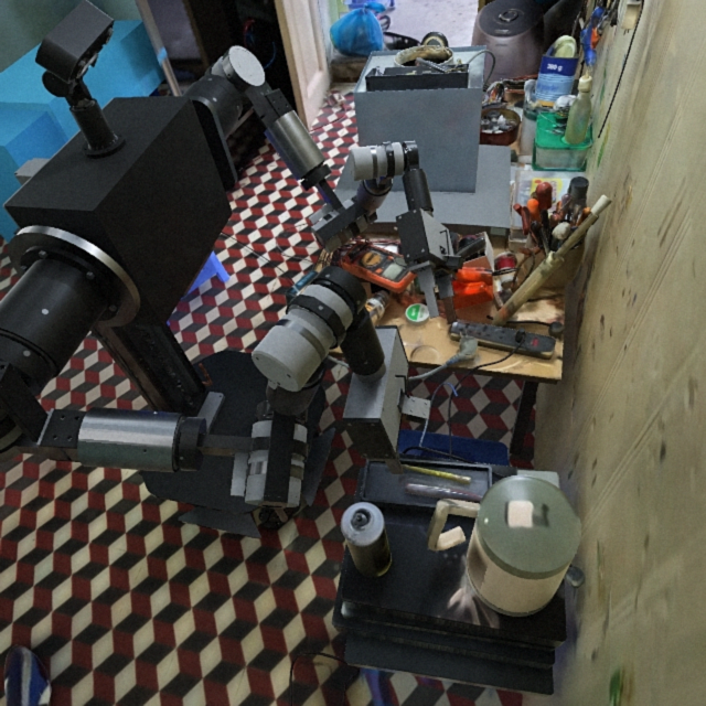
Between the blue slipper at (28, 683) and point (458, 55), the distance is 208.9 centimetres.
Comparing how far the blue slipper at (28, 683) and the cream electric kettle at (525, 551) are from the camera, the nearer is the cream electric kettle.
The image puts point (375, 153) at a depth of 91.0 centimetres.
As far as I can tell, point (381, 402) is 58.1 centimetres from the camera.
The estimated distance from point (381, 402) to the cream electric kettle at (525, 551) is 33.6 centimetres.
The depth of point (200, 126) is 97.6 centimetres.
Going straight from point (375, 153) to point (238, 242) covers 181.2 centimetres.
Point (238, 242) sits 260.6 centimetres from the camera.
